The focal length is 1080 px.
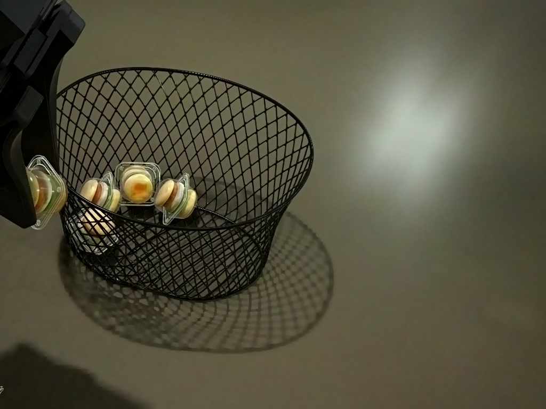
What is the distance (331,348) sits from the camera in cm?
78.9

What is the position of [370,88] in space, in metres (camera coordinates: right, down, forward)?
(0.094, -0.113, 1.047)

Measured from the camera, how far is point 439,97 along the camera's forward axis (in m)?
1.052

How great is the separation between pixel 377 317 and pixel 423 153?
21.8cm

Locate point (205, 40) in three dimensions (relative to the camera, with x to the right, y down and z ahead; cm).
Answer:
(-6.7, -16.2, 106.7)

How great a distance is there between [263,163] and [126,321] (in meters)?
0.222

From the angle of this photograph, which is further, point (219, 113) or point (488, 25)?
point (488, 25)

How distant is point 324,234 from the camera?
2.888ft

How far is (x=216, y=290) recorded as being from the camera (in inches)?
32.08

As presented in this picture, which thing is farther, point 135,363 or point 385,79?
point 385,79

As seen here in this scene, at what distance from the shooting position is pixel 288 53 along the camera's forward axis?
42.17 inches

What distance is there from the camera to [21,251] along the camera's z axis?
0.815m

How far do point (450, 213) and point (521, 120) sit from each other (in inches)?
6.82

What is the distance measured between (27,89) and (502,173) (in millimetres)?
548

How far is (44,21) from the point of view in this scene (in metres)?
0.570

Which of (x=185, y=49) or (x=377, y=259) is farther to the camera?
(x=185, y=49)

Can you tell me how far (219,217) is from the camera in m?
0.874
